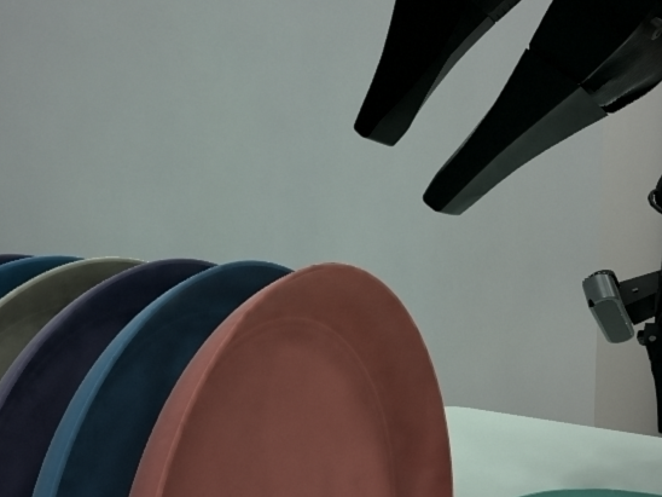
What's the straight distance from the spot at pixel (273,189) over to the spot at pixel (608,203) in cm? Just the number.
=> 145.3
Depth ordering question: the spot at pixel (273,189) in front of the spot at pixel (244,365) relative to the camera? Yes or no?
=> no
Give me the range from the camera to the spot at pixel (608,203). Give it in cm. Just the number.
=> 193.0
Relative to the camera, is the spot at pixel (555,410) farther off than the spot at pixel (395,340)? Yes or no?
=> yes
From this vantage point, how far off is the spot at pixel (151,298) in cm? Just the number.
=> 29.1
